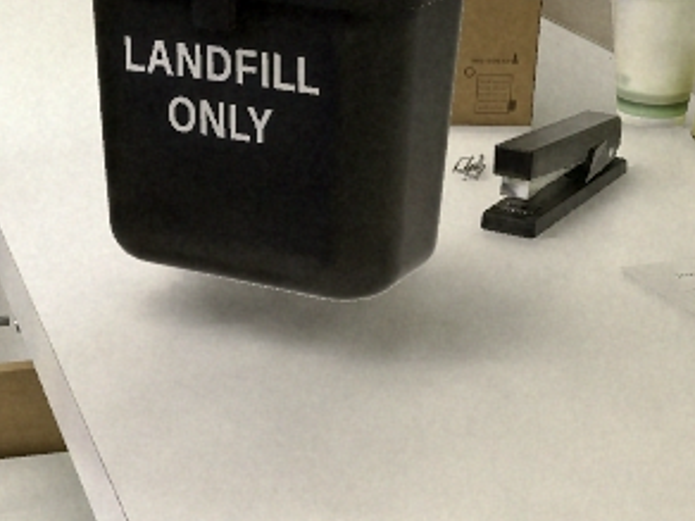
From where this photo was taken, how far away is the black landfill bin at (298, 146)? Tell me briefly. About 85.1 cm from the camera.
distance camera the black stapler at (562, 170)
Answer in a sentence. It's 112.6 cm away.
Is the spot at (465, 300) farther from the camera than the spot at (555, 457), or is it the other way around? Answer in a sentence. It's the spot at (465, 300).
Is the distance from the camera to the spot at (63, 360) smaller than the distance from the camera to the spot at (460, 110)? Yes.
